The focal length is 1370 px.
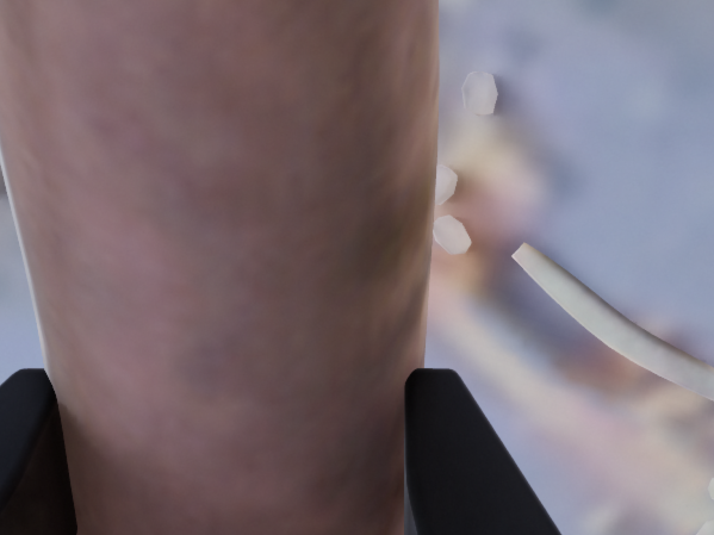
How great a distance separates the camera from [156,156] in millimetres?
80

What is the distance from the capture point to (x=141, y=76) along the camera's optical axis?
3.01 inches

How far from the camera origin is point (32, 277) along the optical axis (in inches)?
3.74

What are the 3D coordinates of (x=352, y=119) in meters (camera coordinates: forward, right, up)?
(0.083, 0.000, 0.009)

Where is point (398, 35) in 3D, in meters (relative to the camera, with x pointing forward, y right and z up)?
(0.083, 0.003, 0.014)

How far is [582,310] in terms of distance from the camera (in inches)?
11.13

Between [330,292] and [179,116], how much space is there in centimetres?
1.8

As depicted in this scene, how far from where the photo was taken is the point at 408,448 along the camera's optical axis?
3.75 inches

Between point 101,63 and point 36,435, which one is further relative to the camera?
point 36,435

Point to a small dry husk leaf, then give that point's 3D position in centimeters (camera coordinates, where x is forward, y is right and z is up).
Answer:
(567,296), at (28.2, 4.3, -0.6)

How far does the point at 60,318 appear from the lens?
0.310ft

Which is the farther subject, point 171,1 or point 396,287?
point 396,287

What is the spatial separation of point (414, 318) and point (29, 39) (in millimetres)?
36

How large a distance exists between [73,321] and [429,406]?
0.026 metres

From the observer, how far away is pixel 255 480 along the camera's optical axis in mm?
99

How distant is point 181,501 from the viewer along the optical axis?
100 millimetres
